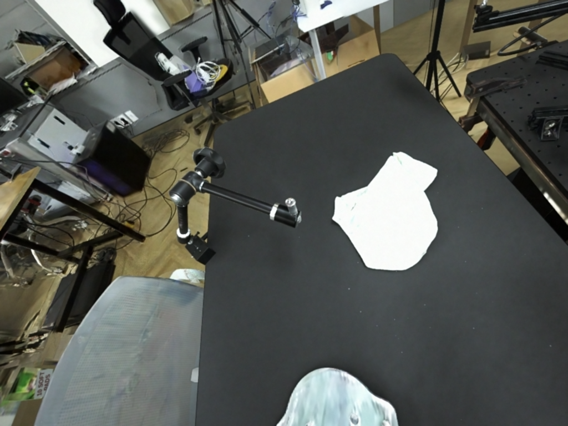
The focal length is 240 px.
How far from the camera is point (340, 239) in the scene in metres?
0.533

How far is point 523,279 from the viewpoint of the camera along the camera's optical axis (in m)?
0.386

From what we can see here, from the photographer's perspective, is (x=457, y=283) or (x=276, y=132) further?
(x=276, y=132)

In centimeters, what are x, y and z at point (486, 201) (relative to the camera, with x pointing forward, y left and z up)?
(46.6, -38.8, 2.2)

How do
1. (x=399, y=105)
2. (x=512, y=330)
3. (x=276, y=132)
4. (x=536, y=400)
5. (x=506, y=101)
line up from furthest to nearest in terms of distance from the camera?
1. (x=276, y=132)
2. (x=399, y=105)
3. (x=506, y=101)
4. (x=512, y=330)
5. (x=536, y=400)

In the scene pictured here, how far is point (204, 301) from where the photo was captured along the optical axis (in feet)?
1.883

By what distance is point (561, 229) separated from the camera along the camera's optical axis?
61.5cm

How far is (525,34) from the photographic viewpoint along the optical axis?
613 millimetres

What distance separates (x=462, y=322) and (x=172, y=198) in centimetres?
52.2

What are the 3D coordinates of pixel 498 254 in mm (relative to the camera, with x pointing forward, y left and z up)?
(415, -367, -72)

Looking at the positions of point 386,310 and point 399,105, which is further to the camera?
point 399,105

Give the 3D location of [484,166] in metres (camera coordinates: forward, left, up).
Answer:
(0.501, -0.414, 0.096)

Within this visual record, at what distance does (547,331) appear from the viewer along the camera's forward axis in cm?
34.7

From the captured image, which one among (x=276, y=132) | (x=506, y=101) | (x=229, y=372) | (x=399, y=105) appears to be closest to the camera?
(x=229, y=372)

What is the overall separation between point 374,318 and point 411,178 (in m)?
0.270

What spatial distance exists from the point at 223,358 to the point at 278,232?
29.0 centimetres

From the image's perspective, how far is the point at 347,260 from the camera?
0.502 metres

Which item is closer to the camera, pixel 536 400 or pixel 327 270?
pixel 536 400

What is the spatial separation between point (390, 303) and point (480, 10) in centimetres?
55.7

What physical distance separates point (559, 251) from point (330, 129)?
548 mm

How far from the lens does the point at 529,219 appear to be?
0.425 meters

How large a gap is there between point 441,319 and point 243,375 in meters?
0.366

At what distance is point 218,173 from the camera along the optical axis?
1.667 feet
